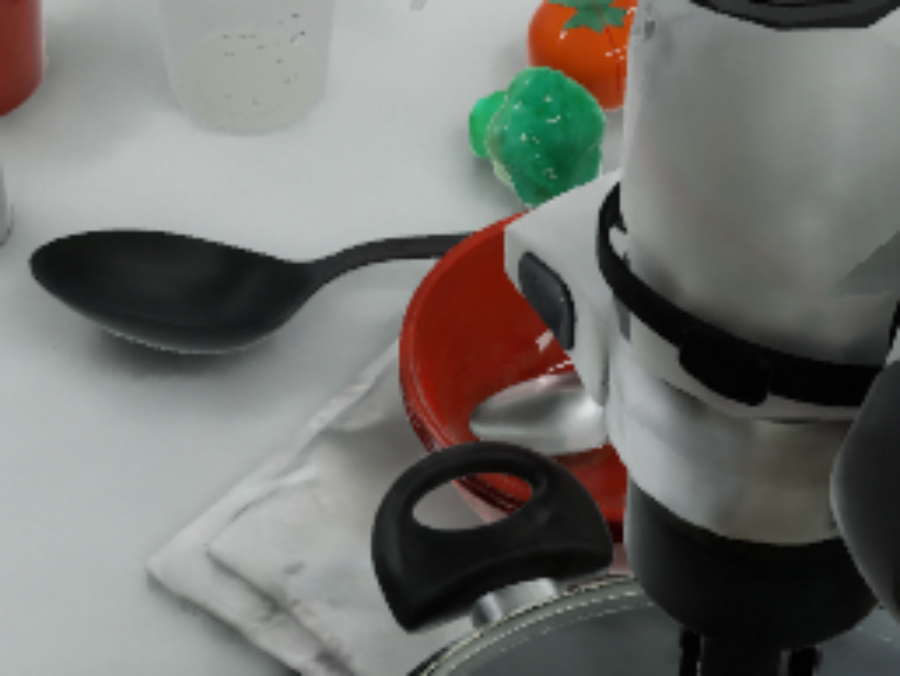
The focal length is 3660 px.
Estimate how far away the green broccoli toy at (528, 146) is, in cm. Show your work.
Physical span ~ 5.0 cm
Edge pixels: (497, 178), (584, 91)
Span in pixels = sqrt((584 - 497)**2 + (178 - 91)**2) = 123 px
Depth = focal length * physical span / span in pixels = 3660 * 5.0 / 123 = 148.8 cm
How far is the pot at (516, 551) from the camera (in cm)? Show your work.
Physical span ~ 8.1 cm
Edge pixels: (379, 588), (581, 480)
Span in pixels = sqrt((581 - 379)**2 + (588 - 480)**2) = 229 px
Depth = focal length * physical span / span in pixels = 3660 * 8.1 / 229 = 129.5 cm
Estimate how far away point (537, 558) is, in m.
1.230
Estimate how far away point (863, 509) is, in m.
0.820
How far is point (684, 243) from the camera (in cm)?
89.5
